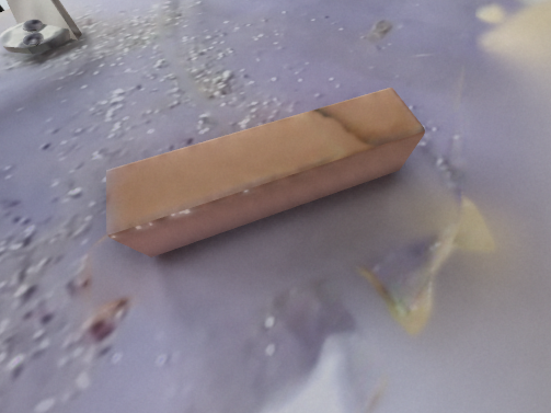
How far into the scene is the short rectangular tube at <311, 150>, counting from the camera? Round it.
6 centimeters

Guess how far the spot at pixel <208, 226> is from the lens. Round it.
7 centimeters

Would the spot at pixel <335, 105> be more than 20 centimeters from the camera in this shot? Yes or no?
no

